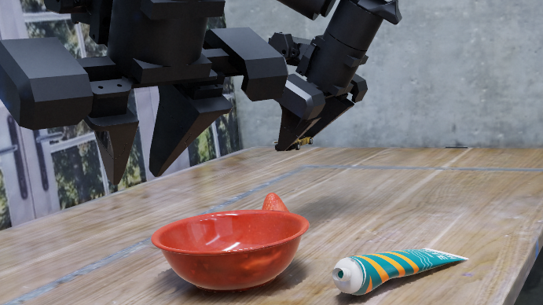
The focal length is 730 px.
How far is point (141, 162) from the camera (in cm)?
136.6
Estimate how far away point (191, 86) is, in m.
0.480
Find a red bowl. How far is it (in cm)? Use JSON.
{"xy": [253, 244], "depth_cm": 82.2}
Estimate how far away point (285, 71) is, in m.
0.497
